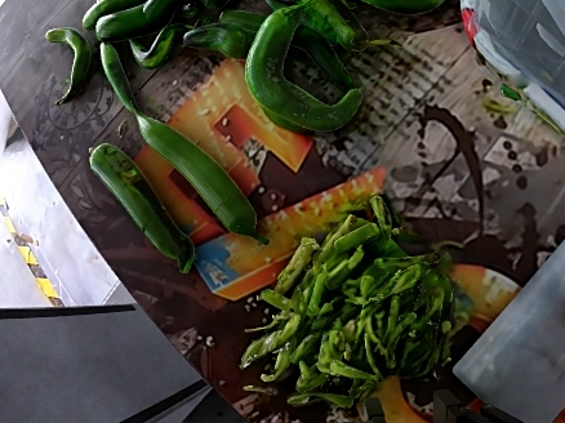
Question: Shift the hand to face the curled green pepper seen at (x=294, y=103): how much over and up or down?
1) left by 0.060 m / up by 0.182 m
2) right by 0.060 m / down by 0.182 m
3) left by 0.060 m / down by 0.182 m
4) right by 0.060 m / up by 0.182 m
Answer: 1)

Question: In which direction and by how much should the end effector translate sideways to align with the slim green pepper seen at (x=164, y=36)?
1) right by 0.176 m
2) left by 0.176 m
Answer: 2)

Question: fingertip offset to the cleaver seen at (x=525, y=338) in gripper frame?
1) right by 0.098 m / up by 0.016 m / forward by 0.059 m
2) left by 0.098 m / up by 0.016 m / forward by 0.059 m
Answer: 1)

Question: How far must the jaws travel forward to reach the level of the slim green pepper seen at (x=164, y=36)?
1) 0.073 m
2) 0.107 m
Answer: 2)

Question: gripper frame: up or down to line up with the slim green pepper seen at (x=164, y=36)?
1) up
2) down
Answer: 1)

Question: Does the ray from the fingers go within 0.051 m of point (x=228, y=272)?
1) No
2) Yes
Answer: 1)

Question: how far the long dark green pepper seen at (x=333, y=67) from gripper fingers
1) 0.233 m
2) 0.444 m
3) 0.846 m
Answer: 1)

